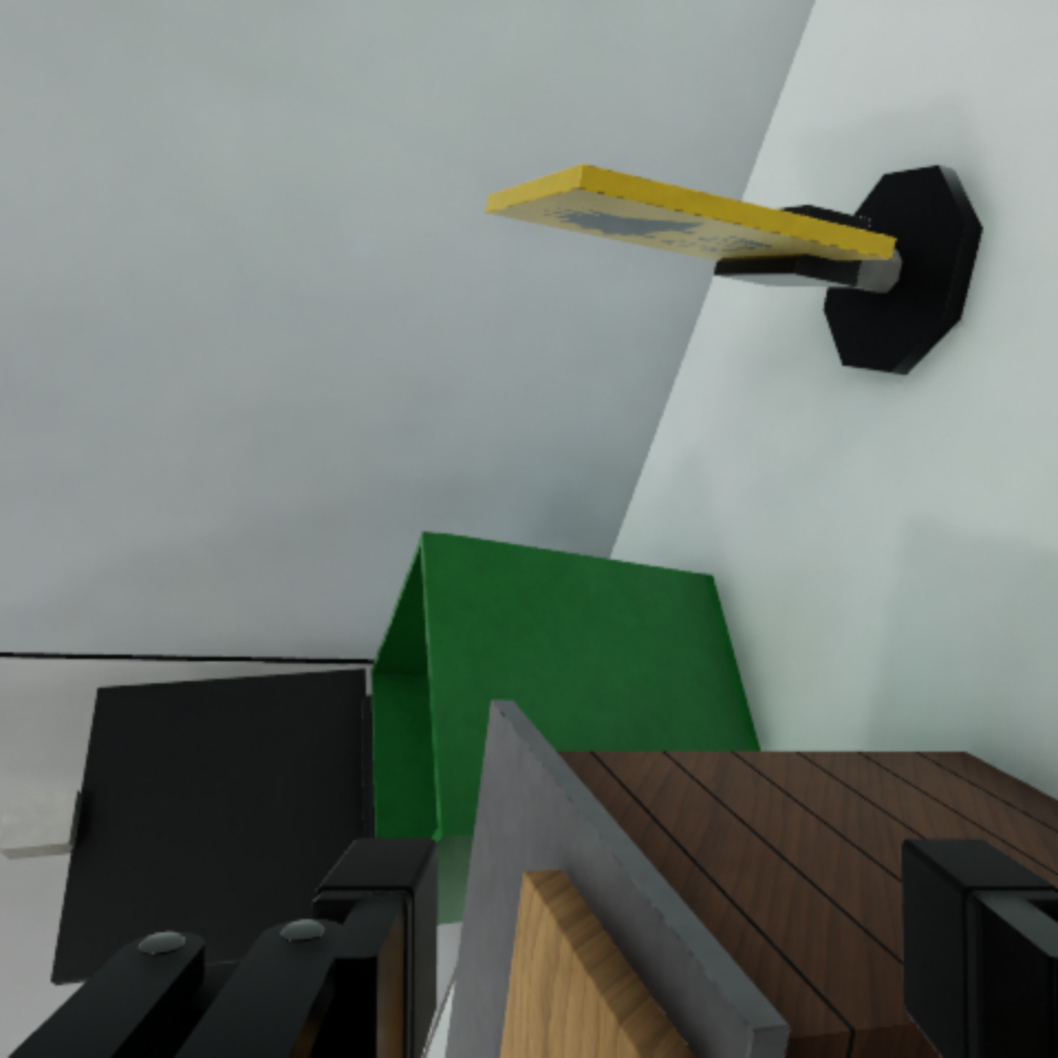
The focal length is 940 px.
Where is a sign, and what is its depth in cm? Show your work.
Location: (583, 208)
Endpoints: (519, 185), (877, 259)
Span in the image = sqrt((877 - 519)**2 + (259 - 185)**2) = 366 px
Actual span ~ 8.8 cm
Depth = focal length * actual span / span in the image = 940 * 8.8 / 366 = 22.6 cm
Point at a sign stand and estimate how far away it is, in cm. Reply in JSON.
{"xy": [922, 287], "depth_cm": 25.5}
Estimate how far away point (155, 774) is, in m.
0.36
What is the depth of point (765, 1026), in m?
0.10
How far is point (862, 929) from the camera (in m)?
0.14
